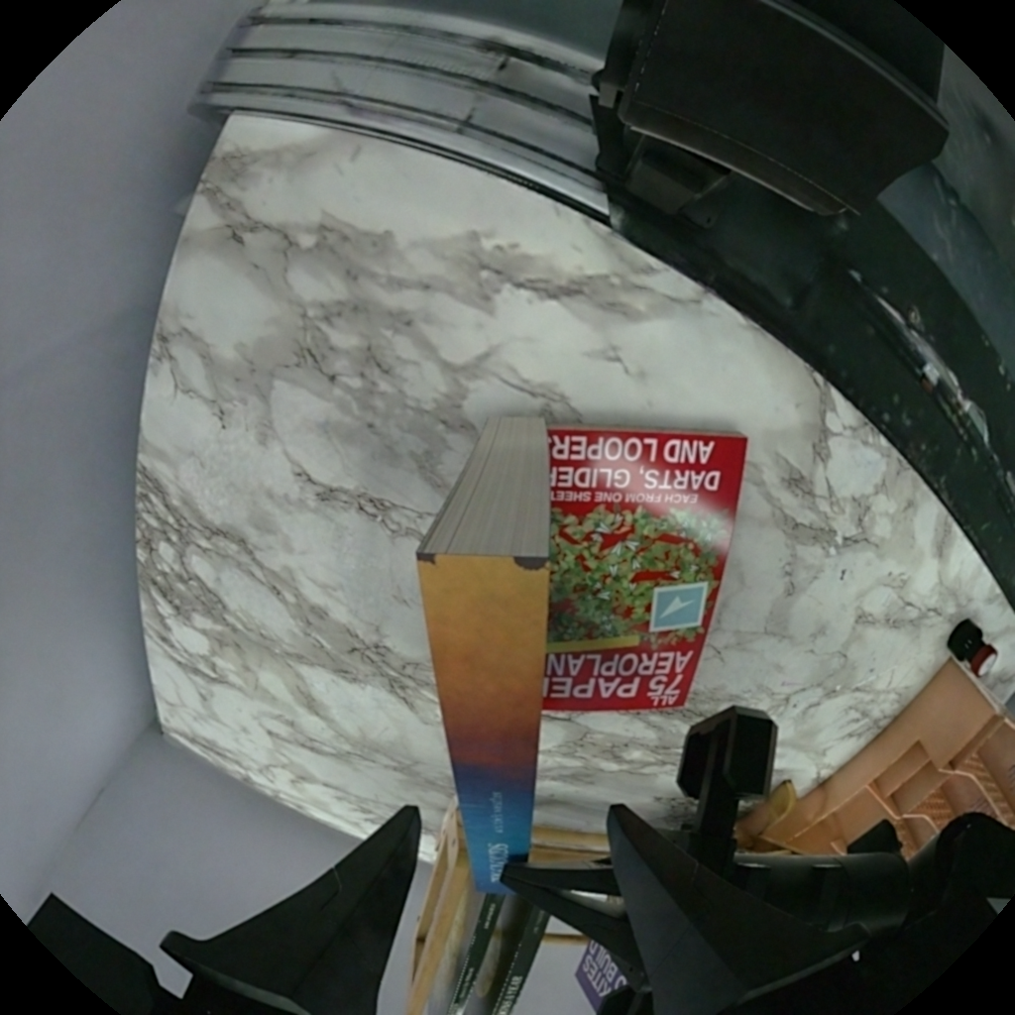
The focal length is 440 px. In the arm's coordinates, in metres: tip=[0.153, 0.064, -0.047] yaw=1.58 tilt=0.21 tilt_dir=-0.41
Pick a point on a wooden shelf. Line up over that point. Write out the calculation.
Wooden shelf: pixel (455, 836)
Going straight down, the gripper lands at: (518, 775)
Gap right in the picture ~ -0.052 m
Gap up in the picture ~ -0.229 m
Picture right, in the arm's axes = (cos(yaw), sin(yaw)) = (cos(1.58), sin(1.58)) = (-0.009, 1.000)
Picture up, in the arm's axes = (-sin(yaw), cos(yaw)) = (-1.000, -0.009)
Move = gap right * picture right + gap up * picture up = -0.052 * (-0.009, 1.000) + (-0.229) * (-1.000, -0.009) = (0.229, -0.050) m
Goal = tip + move = (0.153, 0.064) + (0.229, -0.050) = (0.382, 0.014) m
Distance to move = sqrt(0.229**2 + (-0.050)**2) = 0.234 m
Lined up before the move (within 0.02 m)? 0.234 >= 0.02, so no
